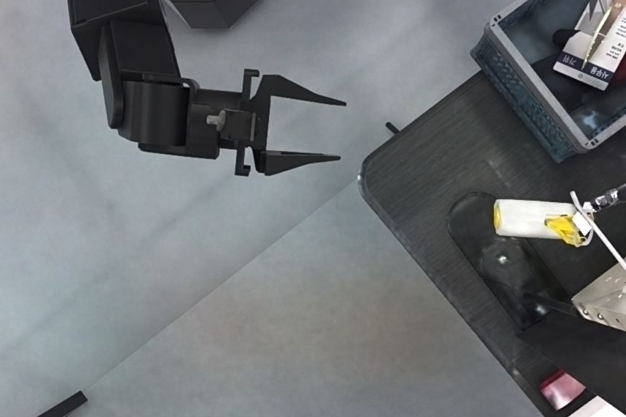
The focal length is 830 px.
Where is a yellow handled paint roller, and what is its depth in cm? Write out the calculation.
Location: (505, 221)
Edge pixels: (540, 238), (546, 201)
Span in the image = sqrt((546 - 540)^2 + (238 - 201)^2) = 37 px
Physical span: about 4.0 cm
Distance from the camera = focal length * physical span / span in the image = 830 * 4.0 / 37 = 89.7 cm
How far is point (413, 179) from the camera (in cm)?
115.3
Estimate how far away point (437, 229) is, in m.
1.147
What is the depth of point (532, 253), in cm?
112.6
